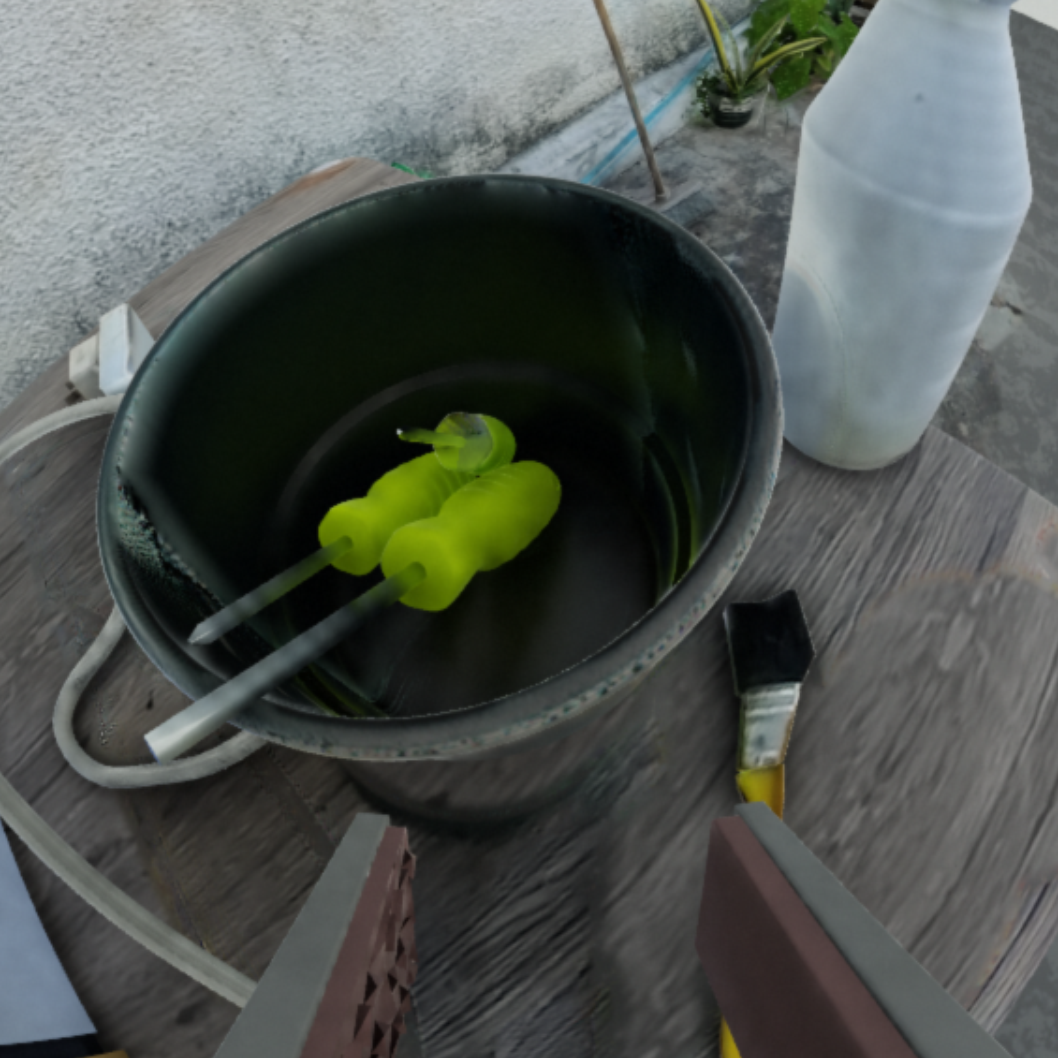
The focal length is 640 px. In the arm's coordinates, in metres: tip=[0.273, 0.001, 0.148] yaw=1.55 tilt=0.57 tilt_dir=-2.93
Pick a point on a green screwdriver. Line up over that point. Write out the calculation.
Green screwdriver: pixel (426, 553)
Spot straight below the gripper: (592, 859)
Offset right in the picture: about -0.037 m
Offset up in the picture: about 0.076 m
Picture right, in the arm's axes = (cos(yaw), sin(yaw)) = (cos(1.55), sin(1.55)) = (0.021, 1.000)
Picture up, in the arm's axes = (-sin(yaw), cos(yaw)) = (-1.000, 0.021)
Move = offset right * picture right + offset up * picture up = -0.037 * (0.021, 1.000) + 0.076 * (-1.000, 0.021) = (-0.077, -0.035) m
New position = tip + move = (0.273, 0.001) + (-0.077, -0.035) = (0.196, -0.034) m
Length of the move = sqrt((-0.077)^2 + (-0.035)^2) = 0.085 m
Lined up to begin with (within 0.02 m)? 0.085 >= 0.02, so no
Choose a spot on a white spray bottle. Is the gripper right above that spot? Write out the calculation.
White spray bottle: pixel (852, 293)
Spot straight below the gripper: (592, 859)
Offset right in the picture: about 0.096 m
Offset up in the picture: about 0.151 m
Picture right, in the arm's axes = (cos(yaw), sin(yaw)) = (cos(1.55), sin(1.55)) = (0.021, 1.000)
Picture up, in the arm's axes = (-sin(yaw), cos(yaw)) = (-1.000, 0.021)
Move = offset right * picture right + offset up * picture up = 0.096 * (0.021, 1.000) + 0.151 * (-1.000, 0.021) = (-0.149, 0.099) m
New position = tip + move = (0.273, 0.001) + (-0.149, 0.099) = (0.124, 0.100) m
Length of the move = sqrt((-0.149)^2 + 0.099^2) = 0.179 m
Lined up (within 0.02 m)? 0.179 >= 0.02, so no
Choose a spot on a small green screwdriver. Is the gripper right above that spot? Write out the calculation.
Small green screwdriver: pixel (461, 440)
Spot straight below the gripper: (592, 859)
Offset right in the picture: about -0.029 m
Offset up in the picture: about 0.111 m
Picture right, in the arm's axes = (cos(yaw), sin(yaw)) = (cos(1.55), sin(1.55)) = (0.021, 1.000)
Picture up, in the arm's axes = (-sin(yaw), cos(yaw)) = (-1.000, 0.021)
Move = offset right * picture right + offset up * picture up = -0.029 * (0.021, 1.000) + 0.111 * (-1.000, 0.021) = (-0.112, -0.027) m
New position = tip + move = (0.273, 0.001) + (-0.112, -0.027) = (0.161, -0.026) m
Length of the move = sqrt((-0.112)^2 + (-0.027)^2) = 0.115 m
Lined up (within 0.02 m)? 0.115 >= 0.02, so no
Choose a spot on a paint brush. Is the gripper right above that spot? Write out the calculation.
Paint brush: pixel (768, 626)
Spot straight below the gripper: (592, 859)
Offset right in the picture: about 0.067 m
Offset up in the picture: about 0.075 m
Picture right, in the arm's axes = (cos(yaw), sin(yaw)) = (cos(1.55), sin(1.55)) = (0.021, 1.000)
Picture up, in the arm's axes = (-sin(yaw), cos(yaw)) = (-1.000, 0.021)
Move = offset right * picture right + offset up * picture up = 0.067 * (0.021, 1.000) + 0.075 * (-1.000, 0.021) = (-0.074, 0.069) m
New position = tip + move = (0.273, 0.001) + (-0.074, 0.069) = (0.199, 0.070) m
Length of the move = sqrt((-0.074)^2 + 0.069^2) = 0.101 m
Lined up (within 0.02 m)? 0.101 >= 0.02, so no
